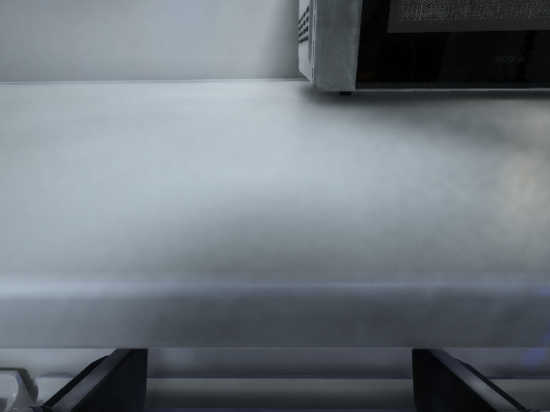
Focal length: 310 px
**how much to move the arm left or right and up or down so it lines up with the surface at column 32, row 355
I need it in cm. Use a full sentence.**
The in-plane displacement between the gripper axis and the surface at column 32, row 355 amounts to 9.6 cm left and 0.5 cm down.

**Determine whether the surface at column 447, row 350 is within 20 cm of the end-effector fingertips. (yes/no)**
yes

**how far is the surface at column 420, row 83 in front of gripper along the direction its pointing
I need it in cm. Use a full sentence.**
For the fingertips to be even with the surface at column 420, row 83, the arm must advance 17.7 cm.

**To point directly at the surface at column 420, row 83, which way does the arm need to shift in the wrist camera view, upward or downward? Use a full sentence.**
For the fingers to point right at the surface at column 420, row 83, the wrist-cam view says move up.

